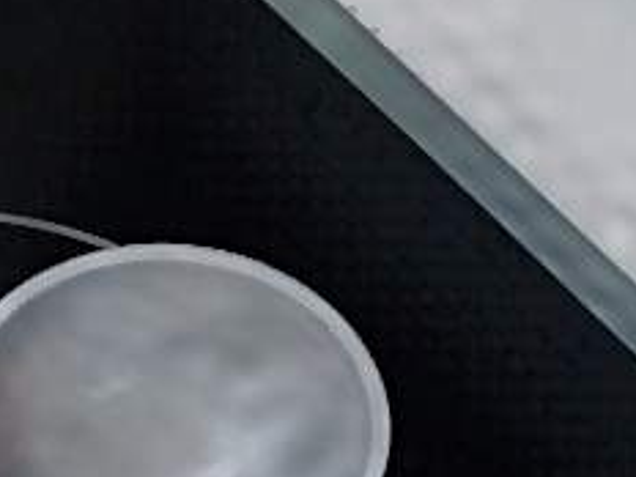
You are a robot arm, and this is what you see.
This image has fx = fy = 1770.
### So how far is the spoon at <168, 423> from the point at <429, 220>, in m? Answer in JSON.
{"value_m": 0.065}

### Which is farther away in this picture, the point at <467, 67> or the spoon at <168, 423>? Answer in JSON.
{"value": "point at <467, 67>"}

### Which object lies further away from the lens, the point at <220, 217> or the point at <105, 404>? Answer in JSON.
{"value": "point at <220, 217>"}

### How far does the point at <168, 429> lie from the point of view of this shot, in m? Answer in JSON.
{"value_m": 0.165}

### How much distance lies between the point at <105, 404> and the point at <132, 80>, point to point, in m? Answer in JSON.
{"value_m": 0.068}

### Which one is less deep in the scene, the point at <330, 439> or the point at <132, 80>? Answer in JSON.
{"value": "point at <330, 439>"}

